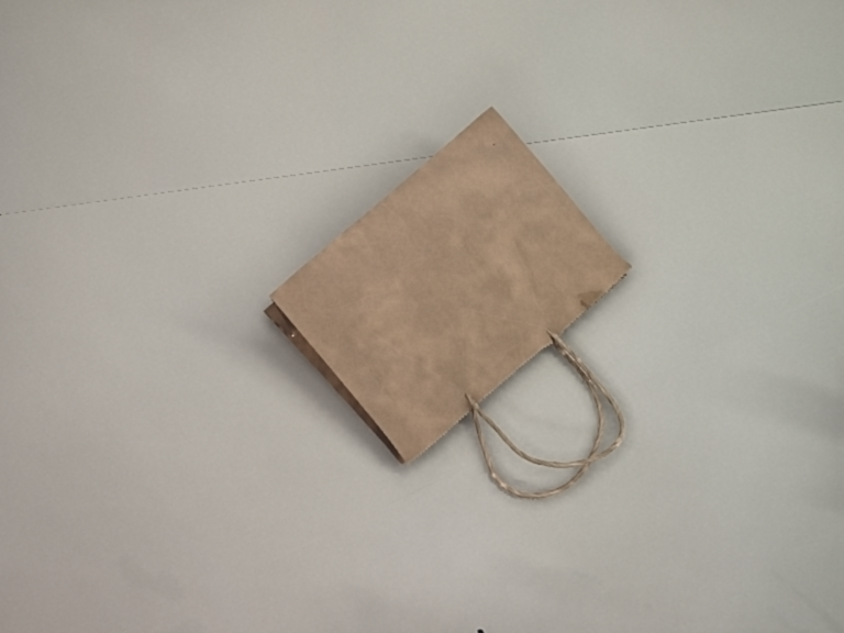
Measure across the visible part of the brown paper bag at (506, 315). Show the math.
Physical size: about 20.9 cm
Opposite edges: (373, 431), (600, 234)
Size in the image = sqrt((600 - 373)^2 + (431 - 234)^2) = 301 px
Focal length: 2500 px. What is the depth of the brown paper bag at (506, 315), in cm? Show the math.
Distance = focal length * physical size / size in the image = 2500 * 20.9 / 301 = 173.6 cm
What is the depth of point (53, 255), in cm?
177.5
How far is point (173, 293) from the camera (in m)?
1.76
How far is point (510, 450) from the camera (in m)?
1.72
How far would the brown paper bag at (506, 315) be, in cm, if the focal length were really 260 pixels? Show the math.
Distance = focal length * physical size / size in the image = 260 * 20.9 / 301 = 18.1 cm
